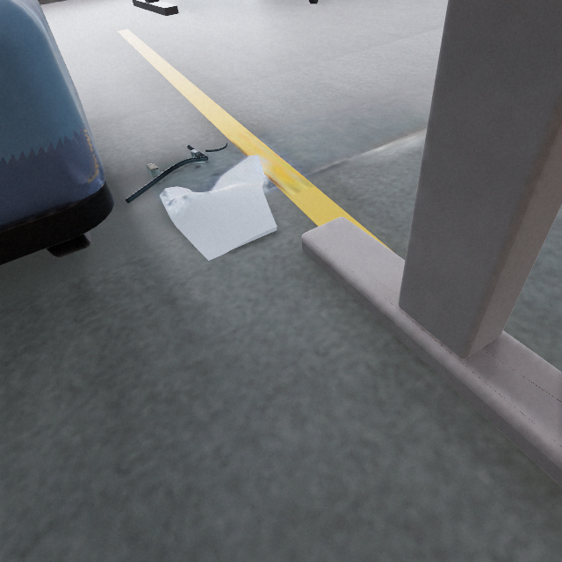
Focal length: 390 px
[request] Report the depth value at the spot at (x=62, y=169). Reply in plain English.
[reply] The spot at (x=62, y=169) sits about 379 mm away.
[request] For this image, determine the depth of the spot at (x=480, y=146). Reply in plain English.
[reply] The spot at (x=480, y=146) sits about 229 mm away.
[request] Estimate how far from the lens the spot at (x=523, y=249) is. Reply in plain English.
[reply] 257 mm, roughly.
